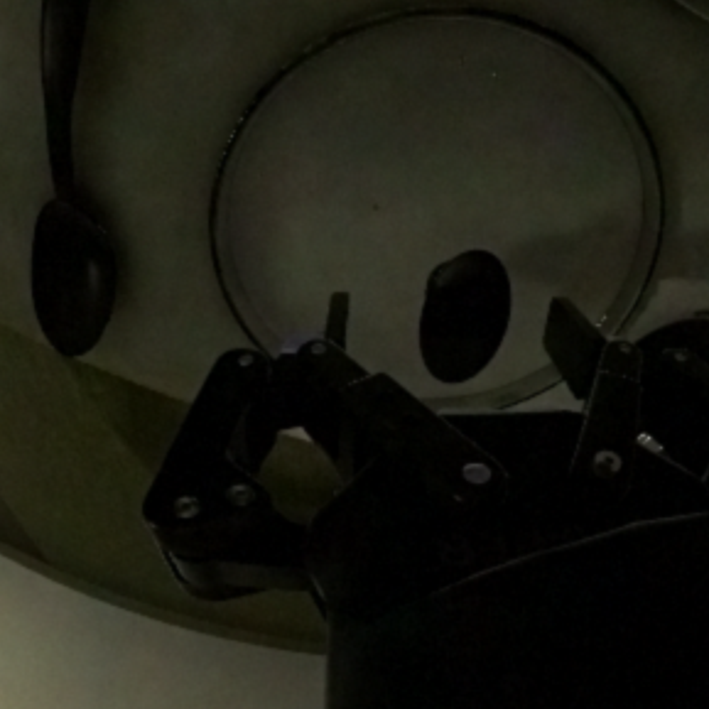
* **which farther the black cooking spoon at [77, 322] or the surface at [234, 141]:** the black cooking spoon at [77, 322]
* **the surface at [209, 170] depth estimate:** 19.3 cm
* **the surface at [545, 457] distance from the black cooking spoon at [77, 322]:** 26.0 cm
* **the surface at [545, 457] camera distance:** 8.3 cm
* **depth reading for the surface at [415, 435]:** 8.2 cm
* **depth reading for the surface at [700, 617]:** 2.7 cm
* **Distance (the surface at [700, 617], the surface at [415, 435]):** 5.9 cm
